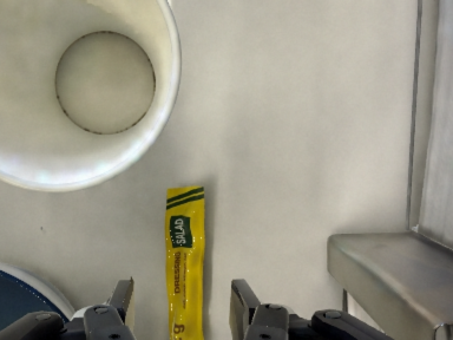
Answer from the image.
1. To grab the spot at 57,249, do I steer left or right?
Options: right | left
left
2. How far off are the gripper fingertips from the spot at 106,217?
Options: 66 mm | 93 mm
93 mm
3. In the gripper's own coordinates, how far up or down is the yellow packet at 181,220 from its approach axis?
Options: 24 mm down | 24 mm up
24 mm up
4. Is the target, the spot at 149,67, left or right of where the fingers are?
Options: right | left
left
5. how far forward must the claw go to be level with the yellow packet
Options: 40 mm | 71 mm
71 mm
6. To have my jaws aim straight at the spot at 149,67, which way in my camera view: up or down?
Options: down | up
up
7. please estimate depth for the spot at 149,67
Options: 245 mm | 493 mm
245 mm
